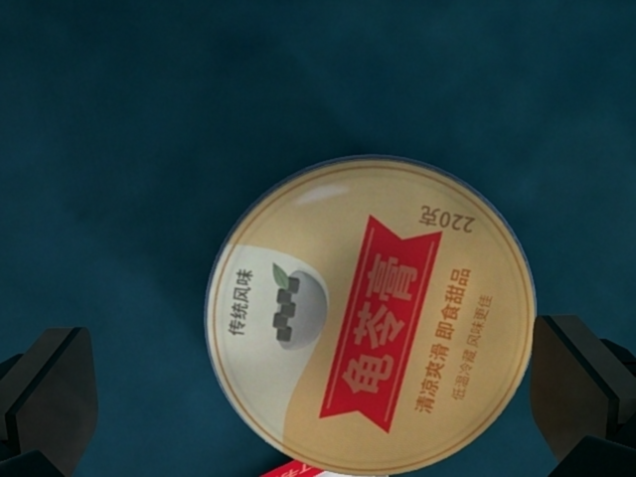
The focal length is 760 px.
[INFO] wrist-cam vertical offset from the gripper's centerline to the spot at pixel column 76, row 114 (centimetres; positive means up): 4.0
[INFO] gripper line-up move for the spot at pixel column 446, row 314 (centimetres; positive means right and up): [3.1, 0.0]
[INFO] vertical aim offset for the spot at pixel column 530, row 35, gripper frame (centimetres; use signs: + is up): 6.2
